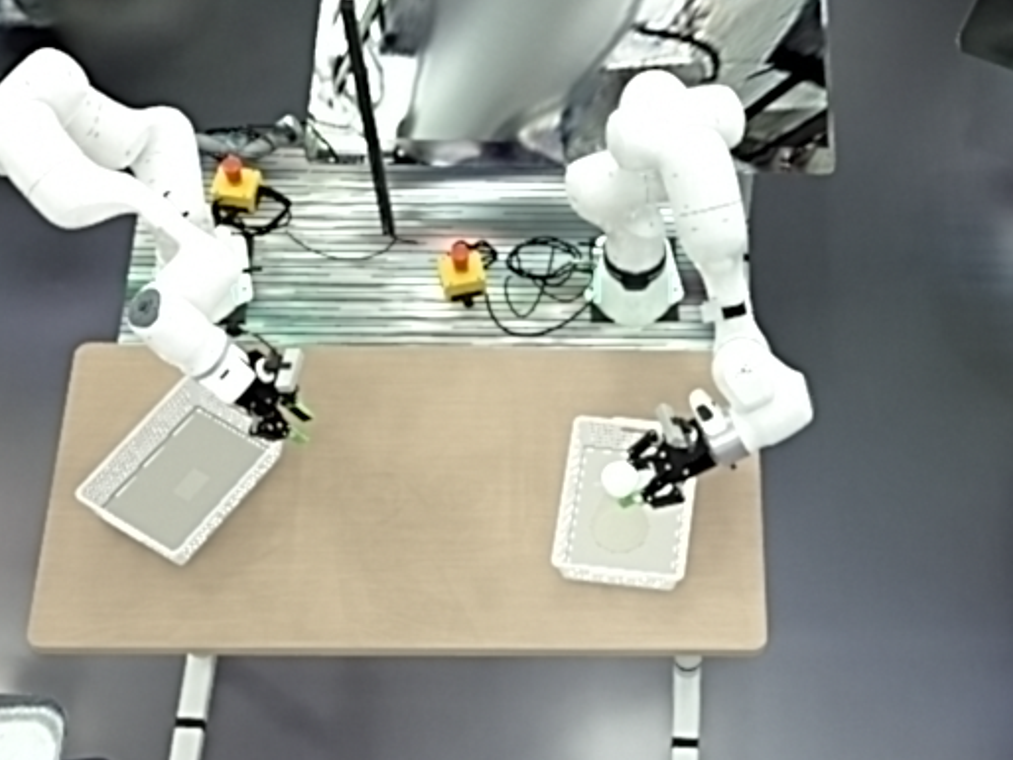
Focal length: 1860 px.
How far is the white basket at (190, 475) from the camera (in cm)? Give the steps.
True span ≈ 21.4 cm
Edge pixels: (136, 429), (230, 513)
Apparent span = √((230 − 136)² + (513 − 429)²) = 126 px
Depth = focal length × true span ÷ apparent span = 1860 × 21.4 ÷ 126 = 315.9 cm
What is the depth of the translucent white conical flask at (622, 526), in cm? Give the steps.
True span ≈ 9.8 cm
Edge pixels: (595, 513), (646, 538)
Apparent span = √((646 − 595)² + (538 − 513)²) = 57 px
Depth = focal length × true span ÷ apparent span = 1860 × 9.8 ÷ 57 = 319.8 cm
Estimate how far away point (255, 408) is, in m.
2.94
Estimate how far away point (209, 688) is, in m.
3.77
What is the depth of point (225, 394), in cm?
284.6
